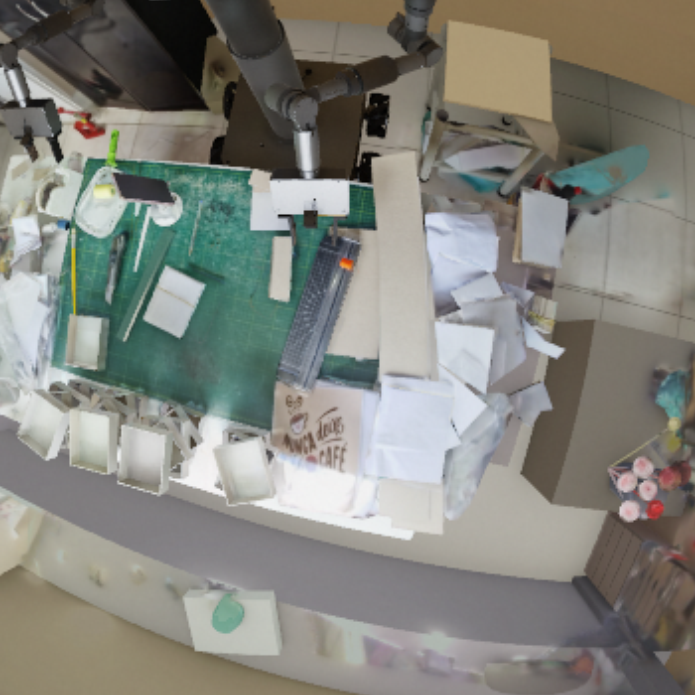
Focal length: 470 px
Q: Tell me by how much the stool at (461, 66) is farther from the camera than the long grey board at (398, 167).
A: My estimate is 206mm.
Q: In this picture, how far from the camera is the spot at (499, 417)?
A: Its depth is about 941mm.
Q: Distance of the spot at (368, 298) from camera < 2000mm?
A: yes
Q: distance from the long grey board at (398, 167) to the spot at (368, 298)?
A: They're about 308mm apart.
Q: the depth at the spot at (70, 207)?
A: 1066mm or so.
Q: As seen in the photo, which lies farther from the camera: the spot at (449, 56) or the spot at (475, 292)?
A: I think the spot at (449, 56).
